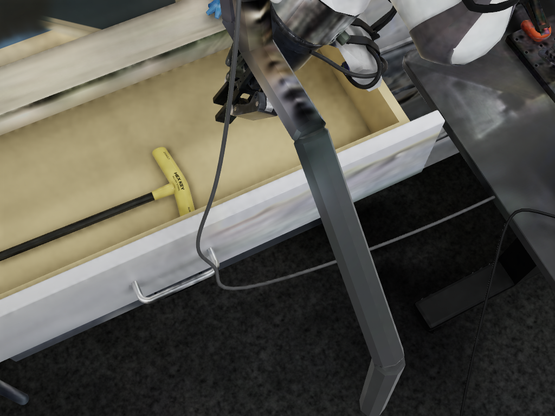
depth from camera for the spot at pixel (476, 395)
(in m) Roughly 1.50 m.
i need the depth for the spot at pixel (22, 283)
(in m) Roughly 0.87 m.
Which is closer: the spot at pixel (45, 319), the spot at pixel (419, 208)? The spot at pixel (45, 319).
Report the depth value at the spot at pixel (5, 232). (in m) Roughly 0.89 m.
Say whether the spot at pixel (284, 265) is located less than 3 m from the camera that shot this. Yes.
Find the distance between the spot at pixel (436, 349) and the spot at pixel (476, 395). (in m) Roughly 0.13 m.
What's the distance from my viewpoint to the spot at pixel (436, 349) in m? Roughly 1.54 m.
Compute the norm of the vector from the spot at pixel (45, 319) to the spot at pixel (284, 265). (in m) Roughly 0.88 m.
